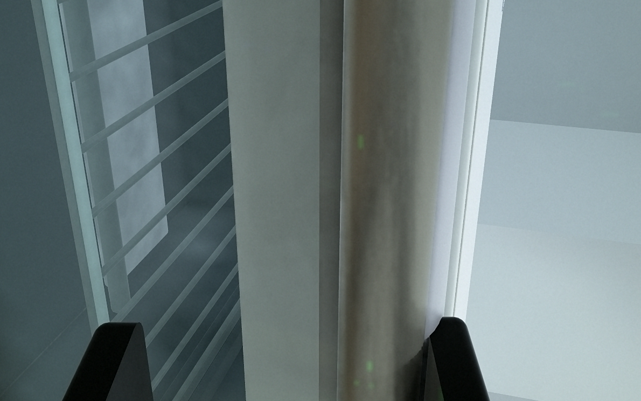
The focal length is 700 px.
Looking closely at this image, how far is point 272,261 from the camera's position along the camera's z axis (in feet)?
0.427

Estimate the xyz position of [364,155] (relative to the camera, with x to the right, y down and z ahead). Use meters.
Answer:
(0.005, -0.005, 0.082)

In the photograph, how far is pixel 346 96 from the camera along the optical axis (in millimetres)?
82

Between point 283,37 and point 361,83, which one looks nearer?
point 361,83

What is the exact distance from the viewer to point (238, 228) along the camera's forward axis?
129mm

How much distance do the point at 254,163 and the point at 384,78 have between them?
49 millimetres

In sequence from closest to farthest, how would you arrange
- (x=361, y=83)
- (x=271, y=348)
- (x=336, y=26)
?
(x=361, y=83)
(x=336, y=26)
(x=271, y=348)

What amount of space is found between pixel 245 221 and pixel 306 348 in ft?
0.096

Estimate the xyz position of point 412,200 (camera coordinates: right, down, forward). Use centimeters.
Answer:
(1.1, 0.0, 8.4)

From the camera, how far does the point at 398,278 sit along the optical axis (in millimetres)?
89

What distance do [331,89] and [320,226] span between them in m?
0.025

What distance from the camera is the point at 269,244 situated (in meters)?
0.129

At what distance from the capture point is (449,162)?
0.088 m

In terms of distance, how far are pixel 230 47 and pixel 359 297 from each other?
4.8 cm

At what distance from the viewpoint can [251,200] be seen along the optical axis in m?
0.126

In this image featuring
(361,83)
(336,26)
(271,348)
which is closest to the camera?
(361,83)

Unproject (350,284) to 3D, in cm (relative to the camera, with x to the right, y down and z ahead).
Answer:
(0.4, 1.1, 9.2)

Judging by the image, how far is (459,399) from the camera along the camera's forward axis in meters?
0.087

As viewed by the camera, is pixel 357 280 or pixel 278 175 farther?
pixel 278 175

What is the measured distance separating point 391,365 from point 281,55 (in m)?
0.051

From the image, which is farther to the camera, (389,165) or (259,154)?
(259,154)

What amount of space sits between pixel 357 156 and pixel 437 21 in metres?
0.018

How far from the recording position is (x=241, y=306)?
13.7 centimetres
